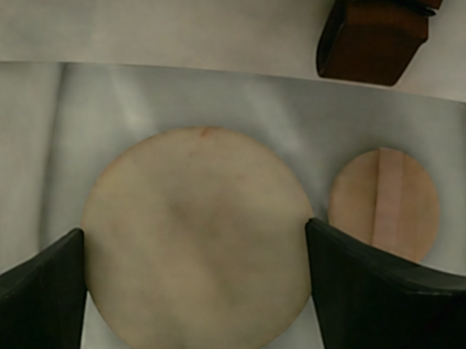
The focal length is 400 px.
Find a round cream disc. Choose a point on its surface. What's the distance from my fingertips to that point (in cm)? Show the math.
Where the fingertips would meet: pixel (197, 216), depth ~ 14.4 cm
Round cream disc: pixel (231, 264), depth ~ 14.0 cm
Forward = object depth - fingertip depth = 14.0 - 14.4 = -0.4 cm
Right of the fingertips ~ 1.2 cm
Down from the fingertips ~ 1.7 cm
Total distance = sqrt(forward**2 + right**2 + down**2) = sqrt((-0.4)**2 + 1.2**2 + 1.7**2) = 2.1 cm
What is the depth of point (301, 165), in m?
0.191
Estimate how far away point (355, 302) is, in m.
0.101
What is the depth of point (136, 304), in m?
0.136
